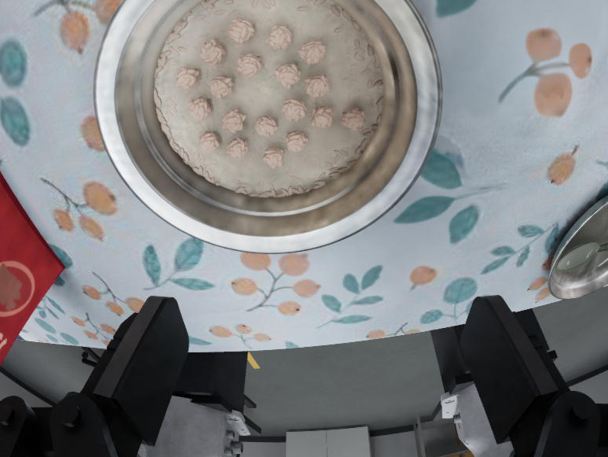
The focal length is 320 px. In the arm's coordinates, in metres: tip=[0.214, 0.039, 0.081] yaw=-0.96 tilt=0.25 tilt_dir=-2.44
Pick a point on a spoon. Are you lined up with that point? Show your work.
Spoon: pixel (584, 256)
Spot straight below the gripper: (319, 170)
Error right in the picture ≈ 0.232 m
Error up in the picture ≈ -0.085 m
Picture right, in the arm's axes = (cos(yaw), sin(yaw)) = (cos(-0.96), sin(-0.96)) = (0.574, -0.819)
Picture up, in the arm's axes = (-sin(yaw), cos(yaw)) = (0.819, 0.574)
Move = error right · picture right + error up · picture up = 0.232 · (0.574, -0.819) + (-0.085) · (0.819, 0.574) = (0.064, -0.239) m
Target = tip + move = (0.214, 0.039) + (0.064, -0.239) = (0.278, -0.200) m
Distance to move = √(0.064² + (-0.239)²) = 0.247 m
Lined up (within 0.02 m)? 0.247 ≥ 0.02, so no
